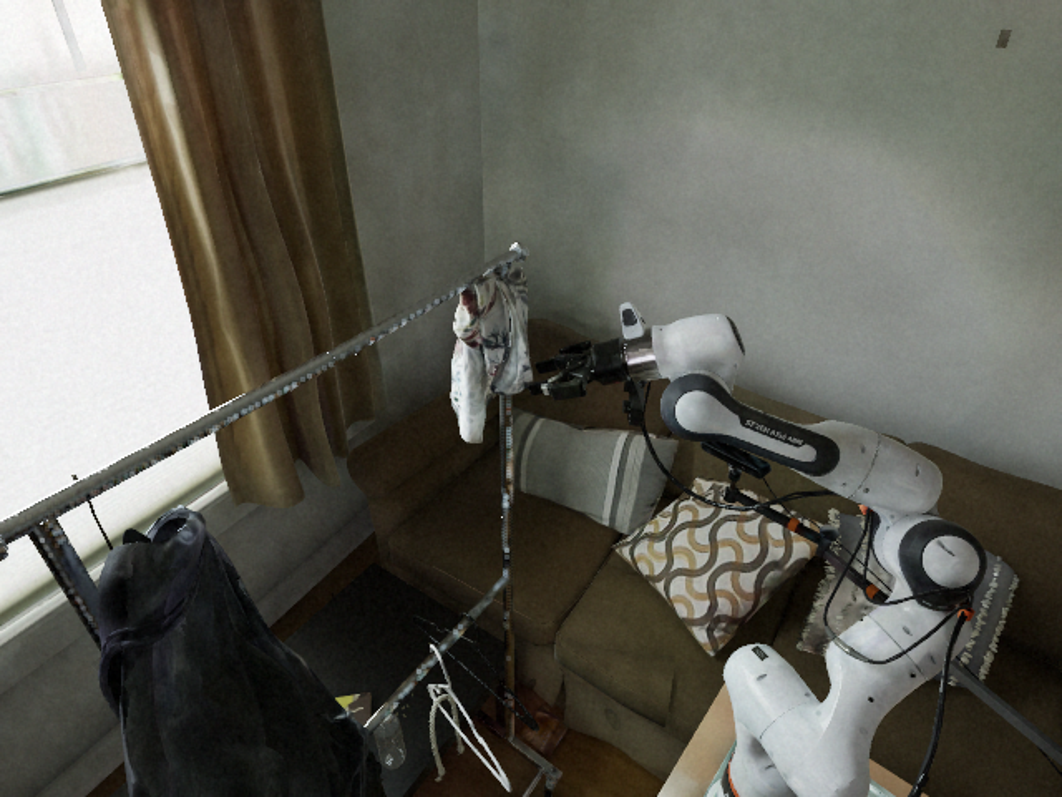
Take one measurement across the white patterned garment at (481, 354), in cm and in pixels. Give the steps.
True size ≈ 13.5 cm
Edges: (453, 354), (529, 354)
Size in the image = 529 − 453 = 76 px
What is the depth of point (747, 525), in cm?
191.8
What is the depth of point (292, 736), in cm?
90.9
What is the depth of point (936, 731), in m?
0.782
